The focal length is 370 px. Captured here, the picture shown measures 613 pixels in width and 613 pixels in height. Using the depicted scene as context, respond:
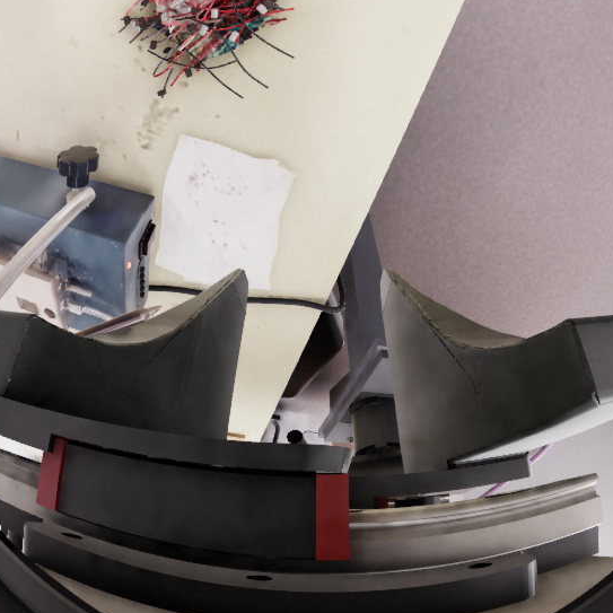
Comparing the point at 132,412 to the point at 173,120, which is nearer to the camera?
the point at 132,412

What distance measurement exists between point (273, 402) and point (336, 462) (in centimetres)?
46.2

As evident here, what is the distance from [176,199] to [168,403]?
21.9cm

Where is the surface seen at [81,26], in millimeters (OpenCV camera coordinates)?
(-155, -178, 163)

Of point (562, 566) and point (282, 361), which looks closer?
point (562, 566)

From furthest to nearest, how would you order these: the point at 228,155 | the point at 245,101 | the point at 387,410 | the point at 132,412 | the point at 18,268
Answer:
the point at 387,410, the point at 228,155, the point at 245,101, the point at 18,268, the point at 132,412

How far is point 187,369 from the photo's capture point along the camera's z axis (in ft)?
0.30

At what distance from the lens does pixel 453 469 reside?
0.236 feet

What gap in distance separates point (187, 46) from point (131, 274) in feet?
0.52

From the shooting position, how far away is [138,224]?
23.1cm

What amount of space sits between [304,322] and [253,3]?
0.28m

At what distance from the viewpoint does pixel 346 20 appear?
171 mm

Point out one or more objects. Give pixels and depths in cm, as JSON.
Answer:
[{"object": "black power cable", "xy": [333, 309], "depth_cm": 33.2}, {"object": "white paper tissue", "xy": [198, 236], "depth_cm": 28.4}]

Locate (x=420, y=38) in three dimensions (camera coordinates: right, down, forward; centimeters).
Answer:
(6.8, -16.2, 17.6)

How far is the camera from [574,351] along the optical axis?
0.107ft

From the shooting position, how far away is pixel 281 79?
0.657ft

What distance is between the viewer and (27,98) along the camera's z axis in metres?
0.20

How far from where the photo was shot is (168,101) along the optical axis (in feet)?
0.68
